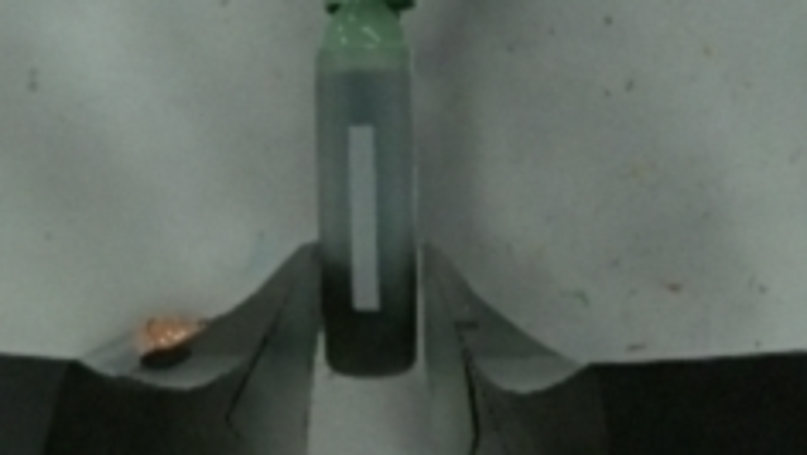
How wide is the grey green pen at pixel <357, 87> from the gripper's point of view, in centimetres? 2.3 cm
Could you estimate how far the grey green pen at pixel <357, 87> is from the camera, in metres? 0.139 m
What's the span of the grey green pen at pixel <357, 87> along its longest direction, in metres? 0.090 m
